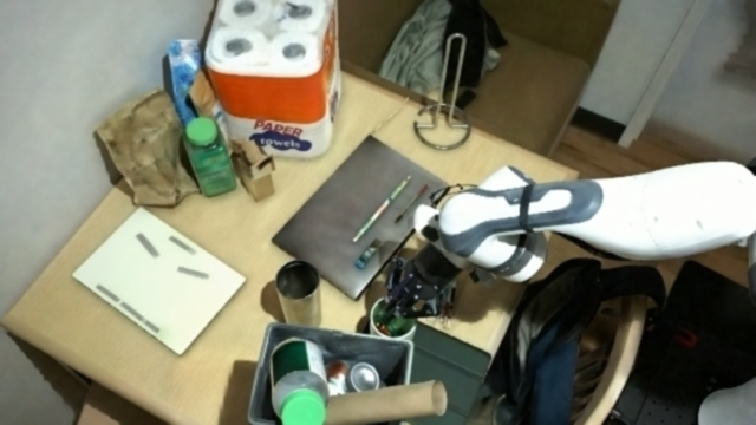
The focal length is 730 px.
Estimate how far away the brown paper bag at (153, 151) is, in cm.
153.1
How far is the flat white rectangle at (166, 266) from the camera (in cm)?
150.4
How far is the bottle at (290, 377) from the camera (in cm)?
101.4
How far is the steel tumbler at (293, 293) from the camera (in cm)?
131.8
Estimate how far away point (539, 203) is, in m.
0.949
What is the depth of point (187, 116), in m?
1.543
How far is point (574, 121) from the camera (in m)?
2.652
